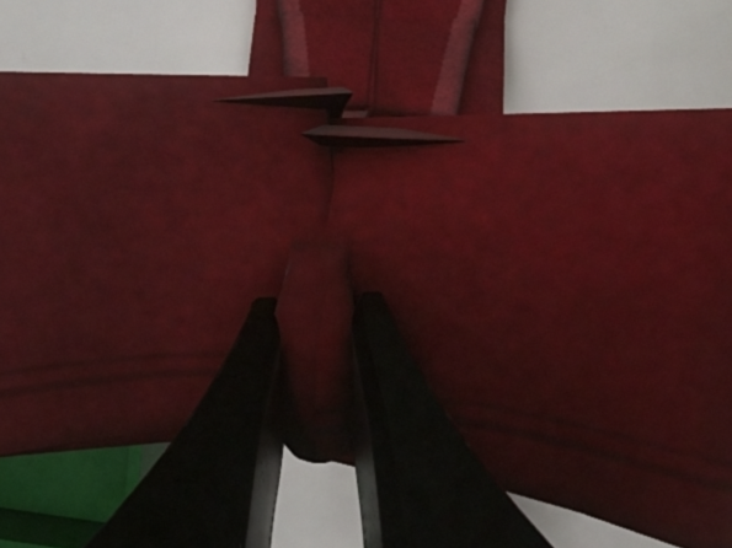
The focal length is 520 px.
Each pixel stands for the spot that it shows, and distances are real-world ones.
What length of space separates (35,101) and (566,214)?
9.5cm

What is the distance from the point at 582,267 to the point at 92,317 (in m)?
0.093

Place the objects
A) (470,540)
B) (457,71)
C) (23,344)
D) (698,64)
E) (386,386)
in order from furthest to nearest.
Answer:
(698,64)
(457,71)
(23,344)
(386,386)
(470,540)

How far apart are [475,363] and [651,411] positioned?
3.0cm

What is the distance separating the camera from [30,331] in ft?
0.317

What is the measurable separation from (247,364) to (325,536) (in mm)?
325

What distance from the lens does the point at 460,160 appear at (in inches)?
3.82

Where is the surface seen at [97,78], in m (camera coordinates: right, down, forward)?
(-0.049, -0.036, 0.090)

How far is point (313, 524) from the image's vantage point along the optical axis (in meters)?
0.358

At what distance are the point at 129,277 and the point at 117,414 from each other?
0.031m

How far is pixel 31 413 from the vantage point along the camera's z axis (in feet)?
0.332

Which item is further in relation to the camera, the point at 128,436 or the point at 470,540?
the point at 128,436

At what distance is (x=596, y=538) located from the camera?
35.6 centimetres

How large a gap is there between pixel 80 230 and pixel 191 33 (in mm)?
304

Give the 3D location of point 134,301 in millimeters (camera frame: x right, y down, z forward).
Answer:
(-47, 6, 102)

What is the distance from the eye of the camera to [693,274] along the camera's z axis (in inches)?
3.39

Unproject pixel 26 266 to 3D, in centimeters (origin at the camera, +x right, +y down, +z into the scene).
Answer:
(-6.4, -0.1, 9.3)

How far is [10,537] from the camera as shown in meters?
0.324

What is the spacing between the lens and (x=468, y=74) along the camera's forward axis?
32.7 cm

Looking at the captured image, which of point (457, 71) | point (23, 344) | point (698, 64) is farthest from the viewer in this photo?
point (698, 64)

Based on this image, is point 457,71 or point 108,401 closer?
point 108,401

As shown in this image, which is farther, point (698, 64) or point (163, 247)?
point (698, 64)

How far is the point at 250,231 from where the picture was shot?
0.324 feet
